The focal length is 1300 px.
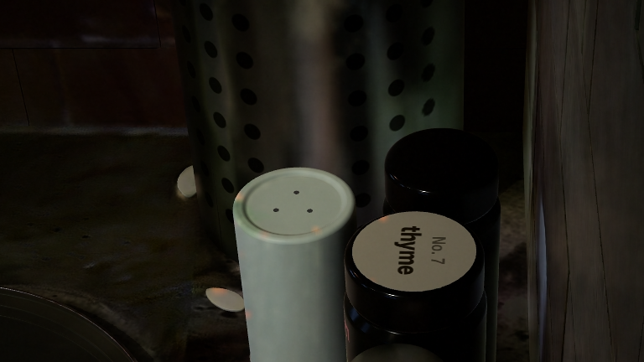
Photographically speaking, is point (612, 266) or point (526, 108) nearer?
point (612, 266)

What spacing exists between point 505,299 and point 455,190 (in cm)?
10.9

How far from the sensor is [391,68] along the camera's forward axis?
45.2 cm

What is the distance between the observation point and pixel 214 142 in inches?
19.10

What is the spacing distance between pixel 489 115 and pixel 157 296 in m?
0.171

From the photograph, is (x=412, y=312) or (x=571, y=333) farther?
(x=412, y=312)

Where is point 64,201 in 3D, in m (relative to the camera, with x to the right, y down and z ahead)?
(-0.110, 0.009, 0.556)

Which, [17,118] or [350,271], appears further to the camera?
[17,118]

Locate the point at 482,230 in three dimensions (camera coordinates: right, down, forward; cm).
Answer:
(5.0, 1.5, 40.7)

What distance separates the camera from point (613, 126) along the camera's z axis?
0.200 meters

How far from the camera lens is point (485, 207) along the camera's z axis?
0.403 meters

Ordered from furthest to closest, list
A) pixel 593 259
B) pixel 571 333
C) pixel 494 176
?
pixel 494 176 → pixel 571 333 → pixel 593 259

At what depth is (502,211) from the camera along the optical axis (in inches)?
21.01

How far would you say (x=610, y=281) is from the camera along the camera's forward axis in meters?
0.199

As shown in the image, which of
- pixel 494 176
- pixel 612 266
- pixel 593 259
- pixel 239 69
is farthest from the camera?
pixel 239 69

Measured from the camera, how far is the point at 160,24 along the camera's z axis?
56.4 centimetres

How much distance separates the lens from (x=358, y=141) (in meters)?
0.465

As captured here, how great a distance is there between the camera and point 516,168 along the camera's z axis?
0.557 meters

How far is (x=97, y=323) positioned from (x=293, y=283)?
0.113 m

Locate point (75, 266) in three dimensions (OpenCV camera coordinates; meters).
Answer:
(-0.099, 0.034, 0.521)

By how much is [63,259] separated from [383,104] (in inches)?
6.05

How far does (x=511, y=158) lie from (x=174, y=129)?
153mm

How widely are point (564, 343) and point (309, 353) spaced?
132 mm
